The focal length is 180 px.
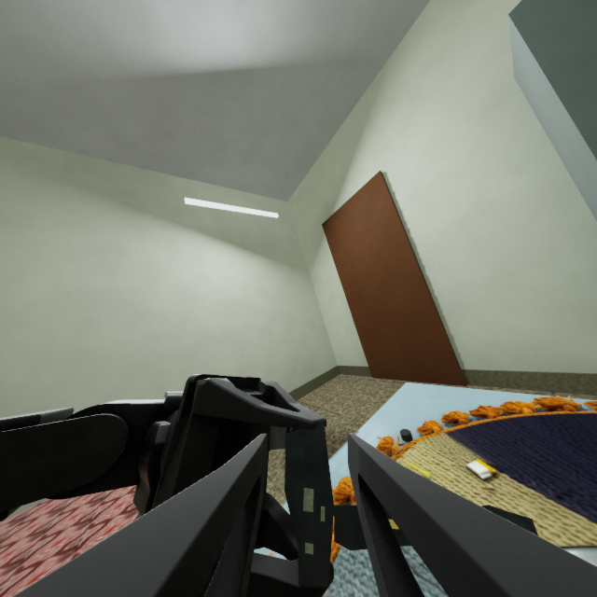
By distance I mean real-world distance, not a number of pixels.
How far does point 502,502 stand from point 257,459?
0.270m

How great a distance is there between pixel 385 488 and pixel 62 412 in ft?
0.847

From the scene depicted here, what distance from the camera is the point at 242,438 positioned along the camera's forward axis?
14.1cm

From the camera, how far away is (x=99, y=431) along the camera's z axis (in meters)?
0.136

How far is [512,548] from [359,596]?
0.733 feet

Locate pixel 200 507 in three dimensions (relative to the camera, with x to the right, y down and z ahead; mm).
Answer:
(-20, 42, 35)

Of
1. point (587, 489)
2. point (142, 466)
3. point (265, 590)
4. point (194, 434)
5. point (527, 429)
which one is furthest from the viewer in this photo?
point (527, 429)

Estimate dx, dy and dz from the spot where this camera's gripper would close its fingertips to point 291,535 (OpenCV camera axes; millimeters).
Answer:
(-8, 51, 8)

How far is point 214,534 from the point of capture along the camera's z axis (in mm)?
34

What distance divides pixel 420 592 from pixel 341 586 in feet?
0.612

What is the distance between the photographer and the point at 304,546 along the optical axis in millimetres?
71

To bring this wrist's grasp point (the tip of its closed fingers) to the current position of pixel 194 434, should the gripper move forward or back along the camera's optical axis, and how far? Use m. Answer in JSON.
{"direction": "forward", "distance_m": 0.028}

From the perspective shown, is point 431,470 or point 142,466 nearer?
point 142,466

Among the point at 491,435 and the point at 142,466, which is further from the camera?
the point at 491,435

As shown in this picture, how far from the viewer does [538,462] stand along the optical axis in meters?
0.193

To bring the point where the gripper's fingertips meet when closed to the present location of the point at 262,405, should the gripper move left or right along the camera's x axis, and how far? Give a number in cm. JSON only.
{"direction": "left", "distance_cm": 2.5}

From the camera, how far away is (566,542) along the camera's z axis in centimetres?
13.5

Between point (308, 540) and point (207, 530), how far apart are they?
0.071 m

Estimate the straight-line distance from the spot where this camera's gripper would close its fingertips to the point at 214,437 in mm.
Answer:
73

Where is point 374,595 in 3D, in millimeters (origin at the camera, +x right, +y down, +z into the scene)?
(58, 228, 136)

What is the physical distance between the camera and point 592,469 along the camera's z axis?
17.3cm

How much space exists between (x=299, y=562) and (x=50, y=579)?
0.284ft

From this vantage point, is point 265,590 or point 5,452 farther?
point 5,452

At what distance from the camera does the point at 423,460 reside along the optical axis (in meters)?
0.232

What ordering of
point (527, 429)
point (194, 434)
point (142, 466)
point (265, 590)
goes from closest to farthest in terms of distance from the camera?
point (265, 590) → point (194, 434) → point (142, 466) → point (527, 429)

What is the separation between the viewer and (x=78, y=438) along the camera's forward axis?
0.130 m

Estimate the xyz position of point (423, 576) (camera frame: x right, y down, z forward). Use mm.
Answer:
(98, 217, 139)
